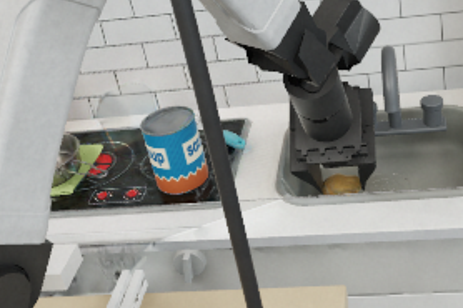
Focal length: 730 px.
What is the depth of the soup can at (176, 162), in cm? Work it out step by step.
Actual size ~ 10.3 cm
Opposite edges: (164, 108), (184, 193)
Size in the image = sqrt((184 - 164)**2 + (193 - 108)**2) = 87 px
Distance = focal length * actual size / size in the image = 730 * 10.3 / 87 = 86.4 cm
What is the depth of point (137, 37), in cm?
98.9
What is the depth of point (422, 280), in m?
0.785
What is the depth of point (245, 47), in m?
0.697
